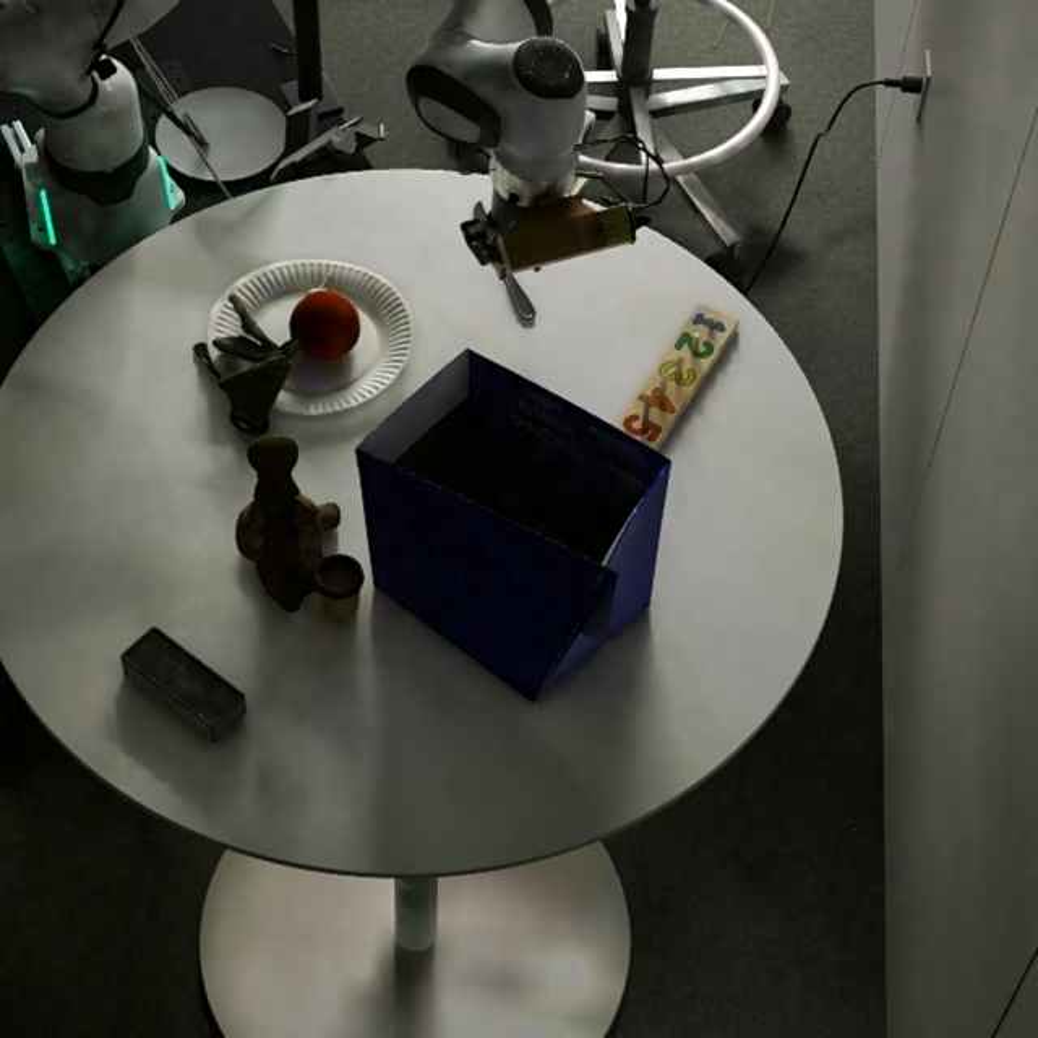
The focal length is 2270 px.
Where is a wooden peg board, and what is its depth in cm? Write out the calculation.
Position in the image: (698, 331)
Edge pixels: (659, 361), (698, 387)
Size in pixels = √((698 − 659)² + (387 − 361)²) = 47 px
Physical size ≈ 5.2 cm
Depth = focal length × physical size ÷ size in pixels = 2270 × 5.2 ÷ 47 = 251.1 cm
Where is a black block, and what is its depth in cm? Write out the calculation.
Position in the image: (205, 714)
Edge pixels: (132, 644), (235, 723)
Size in pixels = √((235 − 132)² + (723 − 644)²) = 130 px
Physical size ≈ 13.0 cm
Depth = focal length × physical size ÷ size in pixels = 2270 × 13.0 ÷ 130 = 227.0 cm
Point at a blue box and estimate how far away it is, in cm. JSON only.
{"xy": [584, 527], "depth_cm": 227.9}
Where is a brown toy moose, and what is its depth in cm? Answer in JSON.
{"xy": [287, 557], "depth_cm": 223.5}
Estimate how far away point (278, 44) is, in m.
2.950
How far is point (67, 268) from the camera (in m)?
2.660
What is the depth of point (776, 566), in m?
2.329
